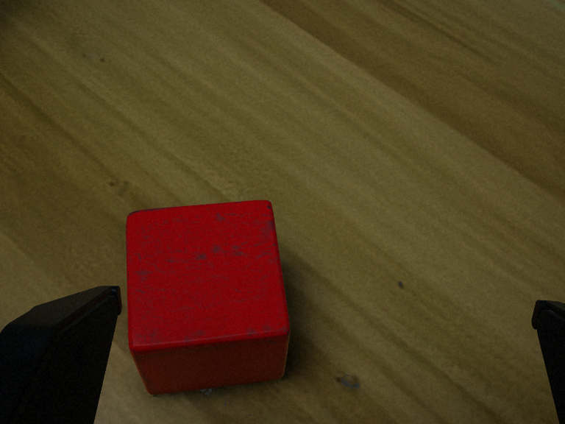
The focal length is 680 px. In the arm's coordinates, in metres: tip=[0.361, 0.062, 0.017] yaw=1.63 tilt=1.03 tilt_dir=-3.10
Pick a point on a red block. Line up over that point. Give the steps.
Red block: at (235, 321)
Where the gripper would land: (297, 416)
Gap right in the picture ≈ -0.018 m
Gap up in the picture ≈ 0.013 m
Picture right, in the arm's axes = (cos(yaw), sin(yaw)) = (cos(1.63), sin(1.63)) = (-0.059, 0.998)
Picture up, in the arm's axes = (-sin(yaw), cos(yaw)) = (-0.998, -0.059)
Move = gap right · picture right + gap up · picture up = -0.018 · (-0.059, 0.998) + 0.013 · (-0.998, -0.059) = (-0.012, -0.019) m
Target = tip + move = (0.361, 0.062) + (-0.012, -0.019) = (0.349, 0.043) m
Length of the move = √((-0.012)² + (-0.019)²) = 0.022 m
Lined up already (within 0.02 m)? 0.022 ≥ 0.02, so no
